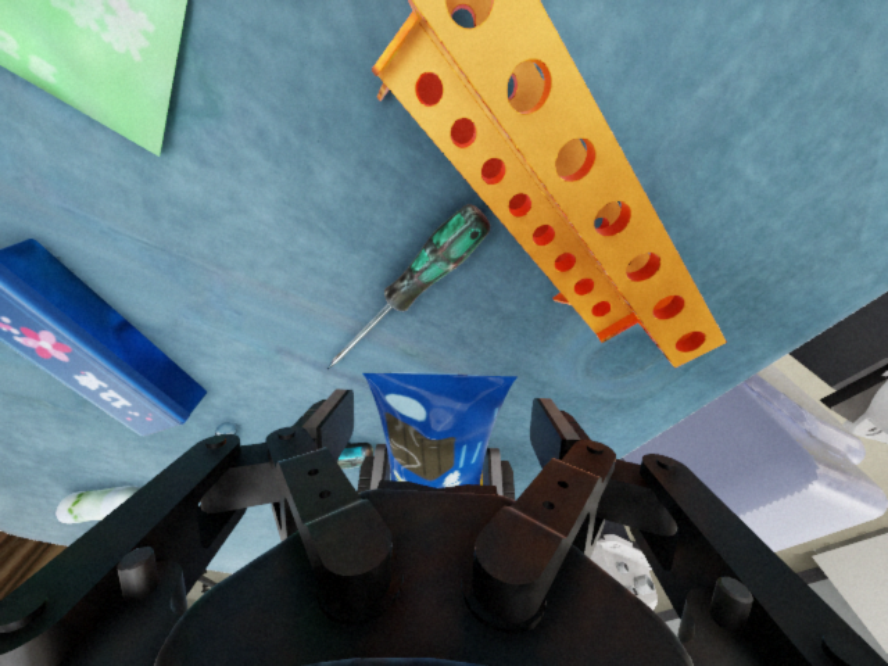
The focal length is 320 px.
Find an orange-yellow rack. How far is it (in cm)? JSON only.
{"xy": [461, 93], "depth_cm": 12.6}
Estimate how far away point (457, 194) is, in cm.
20.3
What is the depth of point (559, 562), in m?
0.061
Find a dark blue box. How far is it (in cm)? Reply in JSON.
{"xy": [47, 285], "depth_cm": 22.1}
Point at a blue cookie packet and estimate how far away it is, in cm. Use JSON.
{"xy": [436, 423], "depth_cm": 13.1}
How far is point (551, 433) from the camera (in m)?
0.119
